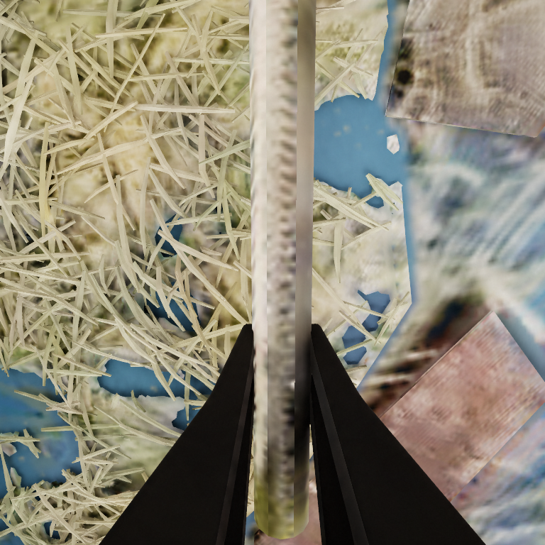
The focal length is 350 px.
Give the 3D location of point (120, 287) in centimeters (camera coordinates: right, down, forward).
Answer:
(-8.2, 0.8, 19.1)

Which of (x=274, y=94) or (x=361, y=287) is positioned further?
(x=361, y=287)

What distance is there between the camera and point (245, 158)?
0.185 meters

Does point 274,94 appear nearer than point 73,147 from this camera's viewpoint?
Yes

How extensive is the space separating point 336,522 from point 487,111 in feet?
0.645

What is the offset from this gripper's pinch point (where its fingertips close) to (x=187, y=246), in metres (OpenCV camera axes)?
(-0.047, -0.034, 0.070)

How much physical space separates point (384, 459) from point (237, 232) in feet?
0.461

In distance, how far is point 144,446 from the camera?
21.3 centimetres

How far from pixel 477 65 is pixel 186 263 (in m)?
0.179

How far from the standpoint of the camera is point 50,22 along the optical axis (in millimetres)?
180

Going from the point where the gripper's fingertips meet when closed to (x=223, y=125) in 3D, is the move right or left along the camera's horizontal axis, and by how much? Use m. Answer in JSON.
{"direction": "left", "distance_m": 0.028}

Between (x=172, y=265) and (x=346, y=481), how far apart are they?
154mm

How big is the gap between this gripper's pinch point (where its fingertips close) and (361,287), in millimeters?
96

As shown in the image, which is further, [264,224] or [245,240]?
[245,240]

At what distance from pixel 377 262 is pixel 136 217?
0.438 ft

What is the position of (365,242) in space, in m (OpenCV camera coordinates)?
(0.051, -0.016, 0.193)

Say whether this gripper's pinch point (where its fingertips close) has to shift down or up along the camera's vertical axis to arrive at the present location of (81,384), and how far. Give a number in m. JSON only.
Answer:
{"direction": "down", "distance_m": 0.045}

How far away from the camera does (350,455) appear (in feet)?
0.211

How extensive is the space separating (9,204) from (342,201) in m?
0.178

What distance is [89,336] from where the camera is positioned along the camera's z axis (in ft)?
0.667

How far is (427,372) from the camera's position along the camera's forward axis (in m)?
0.197

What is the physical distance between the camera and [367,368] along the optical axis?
204 millimetres

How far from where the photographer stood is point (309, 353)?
0.105 metres

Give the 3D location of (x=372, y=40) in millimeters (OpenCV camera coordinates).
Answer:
(50, -117, 178)

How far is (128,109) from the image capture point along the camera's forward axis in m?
0.180
